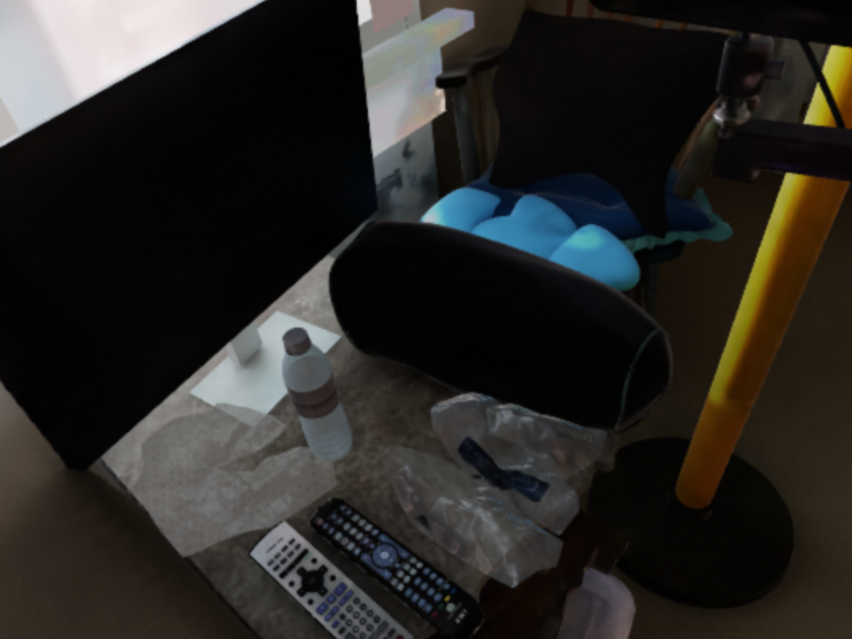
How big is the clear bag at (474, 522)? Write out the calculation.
Real size: about 20.9 cm
Opposite edges: (384, 465), (546, 568)
Size in pixels = sqrt((546 - 384)^2 + (568 - 465)^2) = 192 px
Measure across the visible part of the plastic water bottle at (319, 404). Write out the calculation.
Real size: about 5.1 cm
Opposite edges: (297, 412), (340, 397)
Size in pixels = sqrt((340 - 297)^2 + (412 - 397)^2) = 46 px
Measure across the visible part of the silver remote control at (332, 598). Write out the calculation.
Real size: about 5.2 cm
Opposite edges: (313, 619), (349, 581)
Size in pixels = sqrt((349 - 313)^2 + (619 - 581)^2) = 52 px
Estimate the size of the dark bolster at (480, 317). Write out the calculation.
Real size: about 41.6 cm
Opposite edges: (330, 267), (671, 381)
Size in pixels = sqrt((671 - 330)^2 + (381 - 267)^2) = 360 px
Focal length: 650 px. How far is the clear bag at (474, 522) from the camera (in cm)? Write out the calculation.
Distance = focal length * real size / size in pixels = 650 * 20.9 / 192 = 70.8 cm
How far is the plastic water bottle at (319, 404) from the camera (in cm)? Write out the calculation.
Distance = focal length * real size / size in pixels = 650 * 5.1 / 46 = 72.1 cm
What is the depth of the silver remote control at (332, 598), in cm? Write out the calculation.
Distance = focal length * real size / size in pixels = 650 * 5.2 / 52 = 65.0 cm
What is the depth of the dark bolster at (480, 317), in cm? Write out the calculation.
Distance = focal length * real size / size in pixels = 650 * 41.6 / 360 = 75.1 cm
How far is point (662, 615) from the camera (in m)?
1.15
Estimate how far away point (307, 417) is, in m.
0.74
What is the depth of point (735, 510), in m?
1.20
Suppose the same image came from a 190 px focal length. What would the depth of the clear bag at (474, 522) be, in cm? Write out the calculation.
Distance = focal length * real size / size in pixels = 190 * 20.9 / 192 = 20.7 cm
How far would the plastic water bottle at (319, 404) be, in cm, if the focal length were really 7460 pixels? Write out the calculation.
Distance = focal length * real size / size in pixels = 7460 * 5.1 / 46 = 827.1 cm
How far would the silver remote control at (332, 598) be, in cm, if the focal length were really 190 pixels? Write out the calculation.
Distance = focal length * real size / size in pixels = 190 * 5.2 / 52 = 19.0 cm
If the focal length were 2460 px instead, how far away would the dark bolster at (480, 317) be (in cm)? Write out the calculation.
Distance = focal length * real size / size in pixels = 2460 * 41.6 / 360 = 284.3 cm
